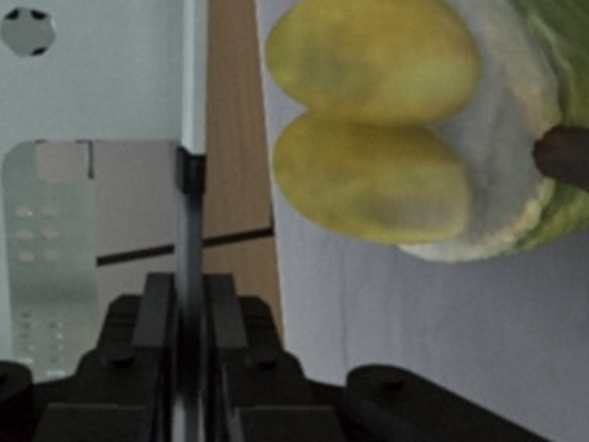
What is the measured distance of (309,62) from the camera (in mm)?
304

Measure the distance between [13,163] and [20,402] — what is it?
0.368 meters

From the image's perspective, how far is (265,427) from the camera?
3.46 inches

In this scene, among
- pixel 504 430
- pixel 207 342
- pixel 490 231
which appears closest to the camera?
pixel 504 430

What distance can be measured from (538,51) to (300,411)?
0.698 feet

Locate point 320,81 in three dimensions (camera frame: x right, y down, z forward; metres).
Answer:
(0.010, -0.055, 0.302)

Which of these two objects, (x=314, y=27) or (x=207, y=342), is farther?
(x=314, y=27)

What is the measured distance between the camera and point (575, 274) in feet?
1.344

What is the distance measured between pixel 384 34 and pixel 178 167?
17.2cm

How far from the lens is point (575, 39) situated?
0.896 ft

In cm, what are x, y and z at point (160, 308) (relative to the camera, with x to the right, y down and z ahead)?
(-2.5, 1.6, 13.3)

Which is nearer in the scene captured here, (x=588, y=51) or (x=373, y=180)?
(x=588, y=51)

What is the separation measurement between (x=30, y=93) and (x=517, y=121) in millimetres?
187

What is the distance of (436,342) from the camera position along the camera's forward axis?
576 mm

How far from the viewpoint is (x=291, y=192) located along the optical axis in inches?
13.41

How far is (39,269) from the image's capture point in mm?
461

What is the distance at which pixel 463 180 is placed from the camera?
0.295 m

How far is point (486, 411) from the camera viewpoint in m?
0.105

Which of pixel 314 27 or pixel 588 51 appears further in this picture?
pixel 314 27

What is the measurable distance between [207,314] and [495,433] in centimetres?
5.4

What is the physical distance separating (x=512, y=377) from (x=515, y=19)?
0.891 feet

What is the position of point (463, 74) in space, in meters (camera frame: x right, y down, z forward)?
(0.059, -0.052, 0.277)

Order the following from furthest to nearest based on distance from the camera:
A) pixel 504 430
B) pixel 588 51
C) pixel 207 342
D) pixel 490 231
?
pixel 490 231
pixel 588 51
pixel 207 342
pixel 504 430
